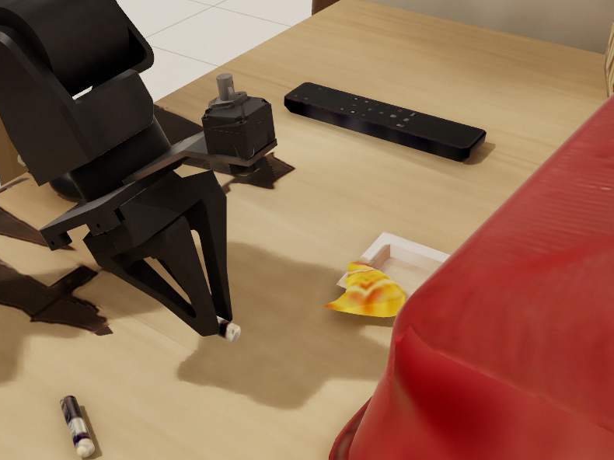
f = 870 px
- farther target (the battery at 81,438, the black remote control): The black remote control
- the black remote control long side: 19 centimetres
